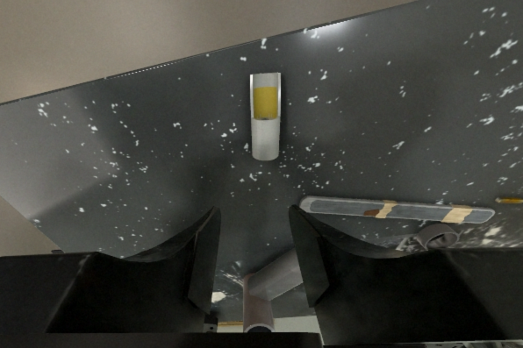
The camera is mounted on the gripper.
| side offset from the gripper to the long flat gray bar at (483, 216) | 24.0 centimetres to the right |
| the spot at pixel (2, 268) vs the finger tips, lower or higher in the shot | lower |
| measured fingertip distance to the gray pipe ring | 21.0 centimetres |
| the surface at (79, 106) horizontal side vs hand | left |
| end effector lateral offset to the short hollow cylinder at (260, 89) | 0.5 centimetres to the right |
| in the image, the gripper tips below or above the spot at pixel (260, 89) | below |
